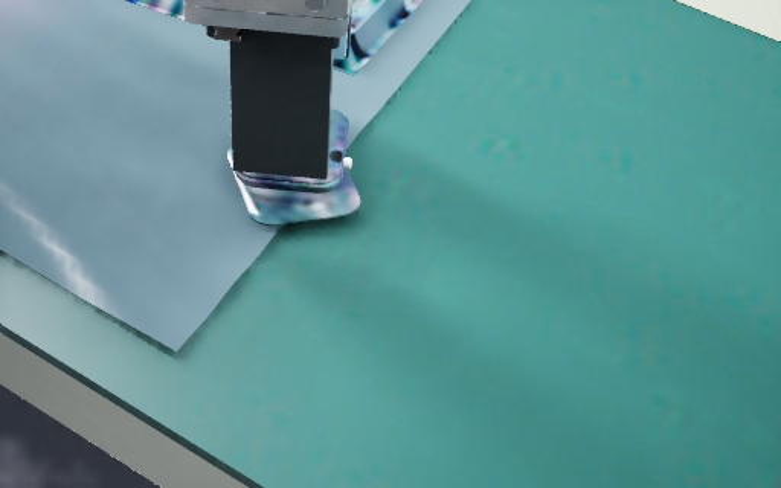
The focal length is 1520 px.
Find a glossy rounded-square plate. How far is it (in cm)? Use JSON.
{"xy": [314, 209], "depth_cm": 50.0}
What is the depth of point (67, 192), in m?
0.503
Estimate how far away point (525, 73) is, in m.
0.578
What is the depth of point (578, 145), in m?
0.545
